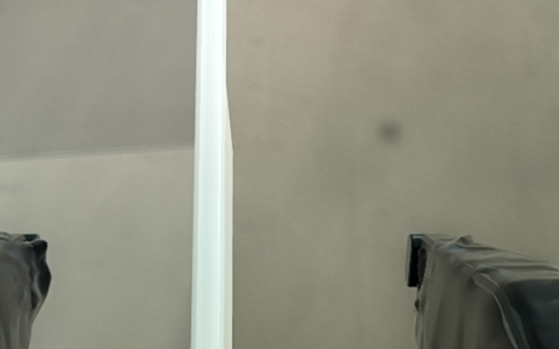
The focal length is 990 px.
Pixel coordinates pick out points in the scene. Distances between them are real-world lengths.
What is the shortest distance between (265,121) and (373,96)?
1.6 centimetres

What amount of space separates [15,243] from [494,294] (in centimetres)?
4.7

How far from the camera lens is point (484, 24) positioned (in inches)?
5.60

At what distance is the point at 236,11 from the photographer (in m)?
0.148

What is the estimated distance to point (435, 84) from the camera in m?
0.139

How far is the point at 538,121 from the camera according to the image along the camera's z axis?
13.5 centimetres

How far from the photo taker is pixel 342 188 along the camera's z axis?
135mm

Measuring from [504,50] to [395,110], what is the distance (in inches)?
0.70

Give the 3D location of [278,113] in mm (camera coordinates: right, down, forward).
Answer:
(0, -9, 141)

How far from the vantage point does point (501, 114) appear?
136mm

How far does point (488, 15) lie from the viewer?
0.143 metres

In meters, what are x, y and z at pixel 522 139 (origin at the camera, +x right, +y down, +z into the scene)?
(0.033, -0.005, 0.135)

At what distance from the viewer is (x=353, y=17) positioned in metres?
0.145

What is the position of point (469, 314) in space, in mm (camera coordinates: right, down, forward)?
(15, 11, 76)

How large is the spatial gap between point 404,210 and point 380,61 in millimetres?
23

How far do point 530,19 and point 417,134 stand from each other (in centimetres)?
2.4

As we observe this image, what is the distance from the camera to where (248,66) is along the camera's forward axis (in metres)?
0.144

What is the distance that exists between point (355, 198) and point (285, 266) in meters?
0.013
